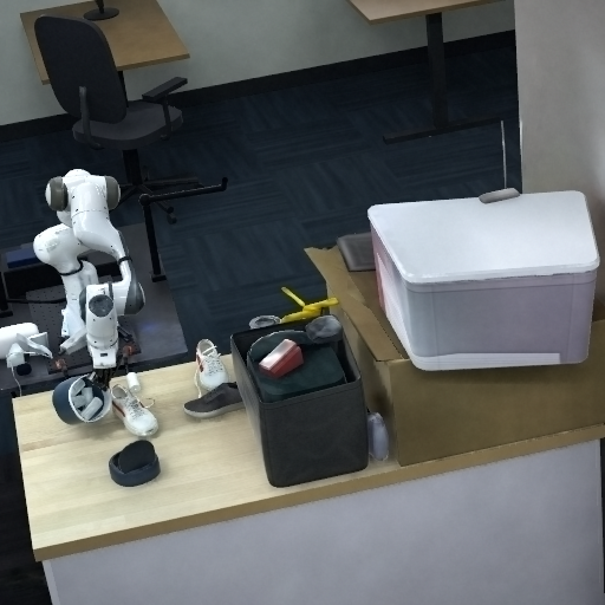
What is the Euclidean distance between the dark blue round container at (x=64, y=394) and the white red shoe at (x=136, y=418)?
0.2 m

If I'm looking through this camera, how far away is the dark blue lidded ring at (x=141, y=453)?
4.4 m

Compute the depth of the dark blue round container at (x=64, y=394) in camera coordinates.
4.6 m

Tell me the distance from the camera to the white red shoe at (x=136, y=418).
4.6 m

